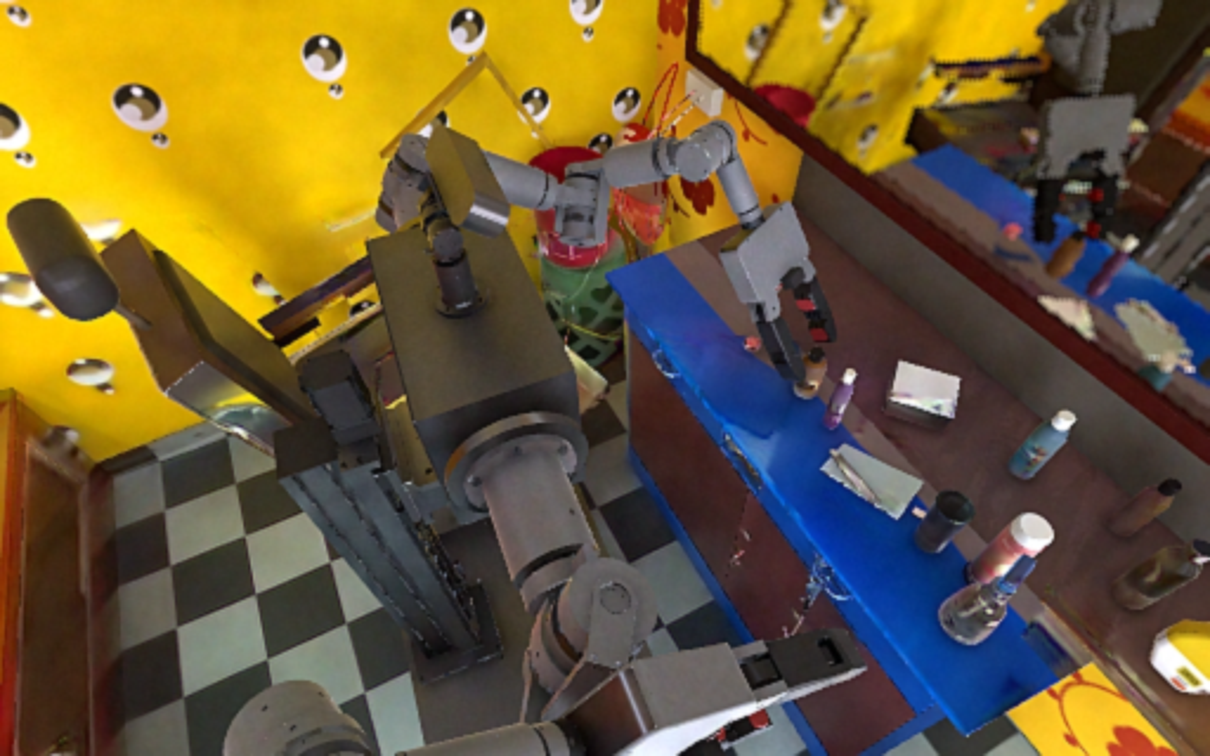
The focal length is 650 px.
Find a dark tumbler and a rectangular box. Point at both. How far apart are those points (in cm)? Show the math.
Dark tumbler: at (937, 530), depth ~ 105.9 cm
Rectangular box: at (925, 395), depth ~ 125.8 cm
Difference in the image plane ~ 22.7 cm
Depth difference = 125.8 - 105.9 = 19.9 cm
Distance = sqrt(difference in the image plane**2 + depth difference**2) = sqrt(22.7**2 + 19.9**2) = 30.2 cm
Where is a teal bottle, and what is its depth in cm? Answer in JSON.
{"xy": [1033, 459], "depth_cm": 115.3}
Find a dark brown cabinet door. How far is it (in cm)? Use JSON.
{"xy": [688, 452], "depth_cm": 166.4}
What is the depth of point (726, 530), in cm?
163.3
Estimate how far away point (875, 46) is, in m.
1.307
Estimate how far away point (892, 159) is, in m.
1.378
